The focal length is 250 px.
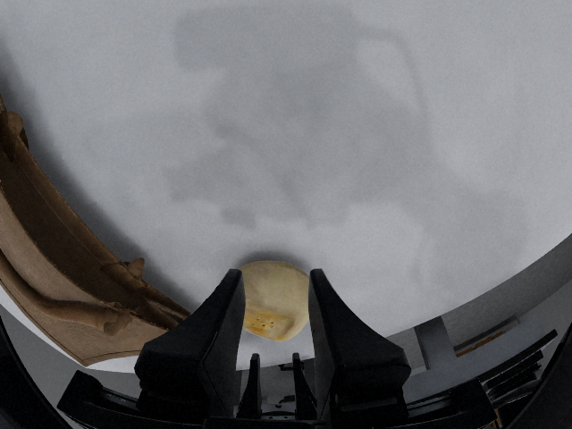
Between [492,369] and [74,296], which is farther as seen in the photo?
[492,369]

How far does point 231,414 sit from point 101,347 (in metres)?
0.274

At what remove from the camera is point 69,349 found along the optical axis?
0.755 ft

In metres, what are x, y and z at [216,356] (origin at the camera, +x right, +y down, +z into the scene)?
(-0.022, 0.045, 0.068)

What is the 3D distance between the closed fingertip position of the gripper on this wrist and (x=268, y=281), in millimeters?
40

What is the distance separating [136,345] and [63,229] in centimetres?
15.2

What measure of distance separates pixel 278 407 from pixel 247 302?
15.8 cm

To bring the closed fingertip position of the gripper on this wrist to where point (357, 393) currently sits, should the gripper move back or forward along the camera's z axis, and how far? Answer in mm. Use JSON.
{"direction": "back", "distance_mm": 67}

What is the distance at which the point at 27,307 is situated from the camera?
18.2cm

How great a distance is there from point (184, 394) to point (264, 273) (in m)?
0.114

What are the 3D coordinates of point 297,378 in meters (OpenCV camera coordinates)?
(0.010, 0.148, 0.189)

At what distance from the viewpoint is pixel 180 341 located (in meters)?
0.063

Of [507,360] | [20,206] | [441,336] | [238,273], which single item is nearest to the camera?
[238,273]

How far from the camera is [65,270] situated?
0.614 ft

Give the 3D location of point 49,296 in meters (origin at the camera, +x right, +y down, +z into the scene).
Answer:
(-0.232, 0.080, 0.153)

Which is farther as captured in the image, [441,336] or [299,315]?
[441,336]

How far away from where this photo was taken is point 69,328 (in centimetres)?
19.2

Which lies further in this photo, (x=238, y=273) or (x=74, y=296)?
(x=74, y=296)

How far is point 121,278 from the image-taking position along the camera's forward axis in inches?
6.78

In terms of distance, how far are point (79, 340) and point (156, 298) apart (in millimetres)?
175

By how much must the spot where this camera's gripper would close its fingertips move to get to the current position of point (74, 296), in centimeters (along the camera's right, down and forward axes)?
(-16.6, 3.0, 1.5)

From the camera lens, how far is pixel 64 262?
178 mm

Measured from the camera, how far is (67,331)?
197 mm

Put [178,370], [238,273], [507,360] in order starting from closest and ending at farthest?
[178,370] < [238,273] < [507,360]

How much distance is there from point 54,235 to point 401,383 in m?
0.264

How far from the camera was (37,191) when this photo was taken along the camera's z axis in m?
0.124

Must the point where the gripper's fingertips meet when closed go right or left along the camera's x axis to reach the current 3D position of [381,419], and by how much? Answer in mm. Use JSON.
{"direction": "right", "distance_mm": 31}
